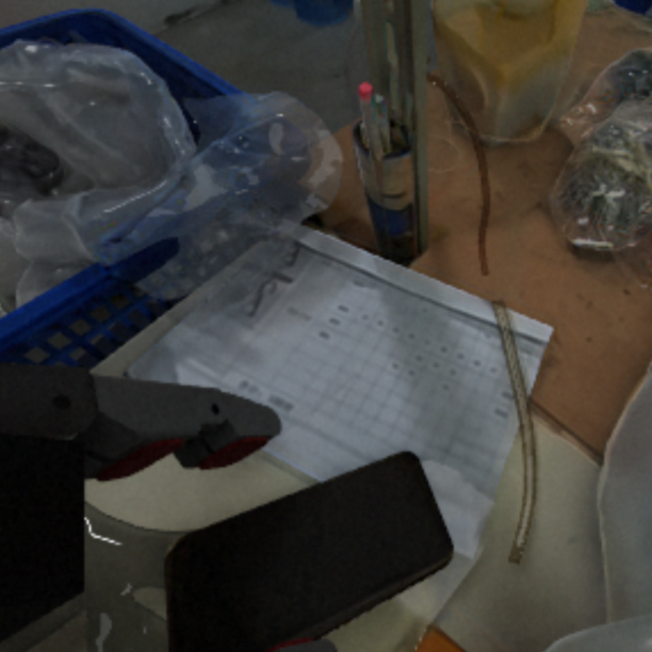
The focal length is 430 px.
**Which has the lower depth value, the large clear bag at pixel <99, 135> or the black mobile phone at pixel <292, 566>?**
black mobile phone

**The surface at <140, 425> — depth, in m? A rough figure will do.**
0.22

**Tell me the distance from the camera to the surface at <302, 331>. Give it in m. A rough figure will do.**
0.40

**closer to camera: the surface at <17, 397> or the surface at <634, 416>?**
surface at <17, 397>

**In this picture, how far from the camera is the surface at <388, 17>, in m? A rough figure will do.**
0.24

**I want to know how far the surface at <605, 165> is from the camera. Give it in m. A rough figure will do.**
0.35

